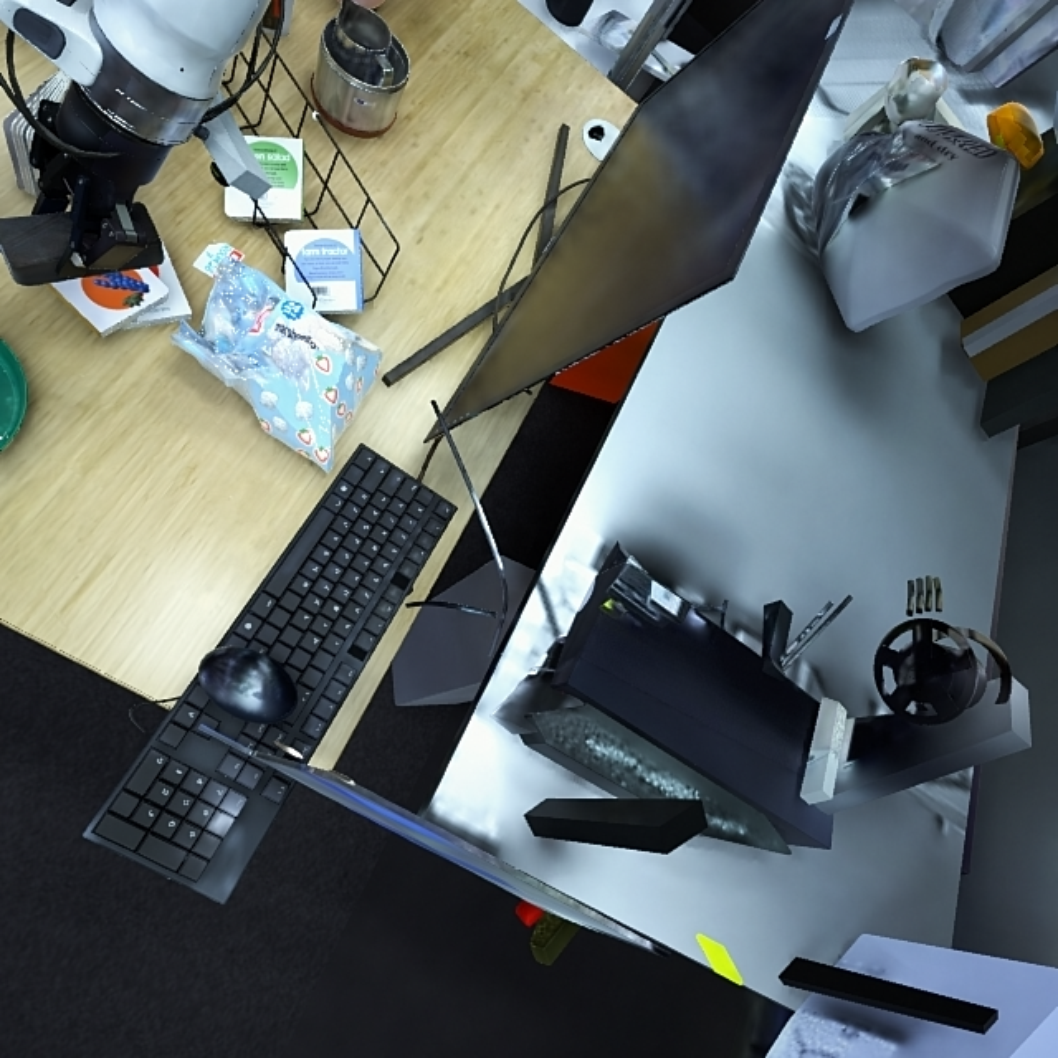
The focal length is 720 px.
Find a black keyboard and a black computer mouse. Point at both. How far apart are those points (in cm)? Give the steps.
Black keyboard: at (351, 567), depth ≈ 74.2 cm
Black computer mouse: at (227, 676), depth ≈ 63.3 cm
Gap across the image ≈ 12.2 cm
Depth gap = 74.2 − 63.3 = 10.9 cm
Distance = √(gap across the image² + depth gap²) = √(12.2² + 10.9²) = 16.4 cm
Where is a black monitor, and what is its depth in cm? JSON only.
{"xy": [741, 96], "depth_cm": 74.1}
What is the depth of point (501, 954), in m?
1.483
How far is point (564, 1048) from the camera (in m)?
1.483
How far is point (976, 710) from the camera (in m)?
0.691
